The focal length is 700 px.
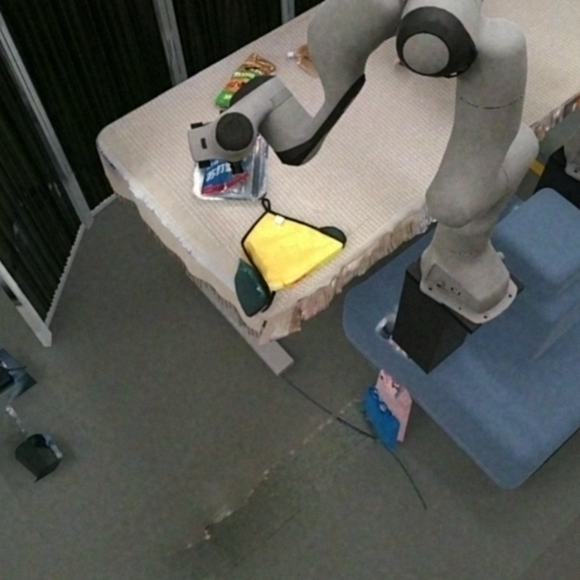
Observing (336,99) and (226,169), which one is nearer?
(336,99)

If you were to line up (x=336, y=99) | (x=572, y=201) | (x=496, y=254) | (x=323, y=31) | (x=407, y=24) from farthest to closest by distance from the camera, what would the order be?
(x=572, y=201)
(x=496, y=254)
(x=336, y=99)
(x=323, y=31)
(x=407, y=24)

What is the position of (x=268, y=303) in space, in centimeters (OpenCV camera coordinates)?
(-4.6, 3.0, 153.3)

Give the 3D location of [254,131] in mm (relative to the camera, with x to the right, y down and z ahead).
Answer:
(-63, -284, 1251)

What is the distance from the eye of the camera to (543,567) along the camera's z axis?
1.934 metres

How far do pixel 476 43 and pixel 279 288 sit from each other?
719mm

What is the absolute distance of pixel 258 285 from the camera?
154.8cm

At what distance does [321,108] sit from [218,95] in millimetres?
689

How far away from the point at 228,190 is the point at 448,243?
0.576 metres

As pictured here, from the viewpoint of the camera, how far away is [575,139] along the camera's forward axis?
1653 millimetres

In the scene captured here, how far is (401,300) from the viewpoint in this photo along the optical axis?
5.607ft

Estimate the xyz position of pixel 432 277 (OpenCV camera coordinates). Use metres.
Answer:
(0.312, -0.027, 1.515)

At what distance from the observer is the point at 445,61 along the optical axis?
0.989 meters

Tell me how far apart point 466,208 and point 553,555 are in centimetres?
125.2

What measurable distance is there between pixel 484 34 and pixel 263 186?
0.757 m

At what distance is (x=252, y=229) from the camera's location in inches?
64.26

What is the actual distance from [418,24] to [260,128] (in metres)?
0.419

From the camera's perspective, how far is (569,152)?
167.7 centimetres

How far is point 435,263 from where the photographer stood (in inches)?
57.72

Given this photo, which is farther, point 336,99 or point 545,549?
point 545,549

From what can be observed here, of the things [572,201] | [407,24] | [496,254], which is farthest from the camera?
[572,201]

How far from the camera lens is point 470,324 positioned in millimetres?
1482

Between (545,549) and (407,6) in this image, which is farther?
(545,549)
